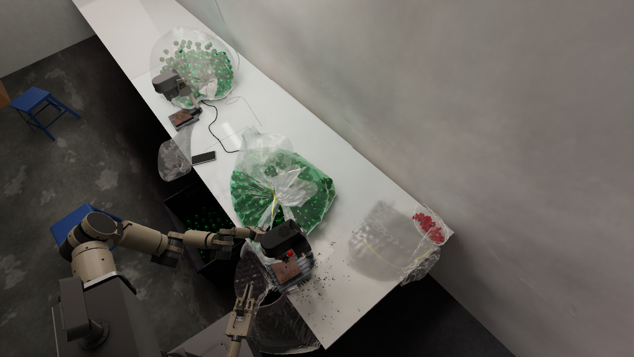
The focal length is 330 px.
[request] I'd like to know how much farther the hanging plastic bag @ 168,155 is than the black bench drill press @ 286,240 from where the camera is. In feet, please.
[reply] 2.5 feet
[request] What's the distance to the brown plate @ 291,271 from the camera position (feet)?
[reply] 5.1 feet
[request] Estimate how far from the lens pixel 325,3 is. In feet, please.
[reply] 4.5 feet
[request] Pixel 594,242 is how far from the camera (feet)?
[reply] 3.3 feet
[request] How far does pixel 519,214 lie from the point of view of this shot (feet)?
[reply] 3.9 feet
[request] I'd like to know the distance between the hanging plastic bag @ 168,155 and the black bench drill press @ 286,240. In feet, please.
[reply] 3.8 feet
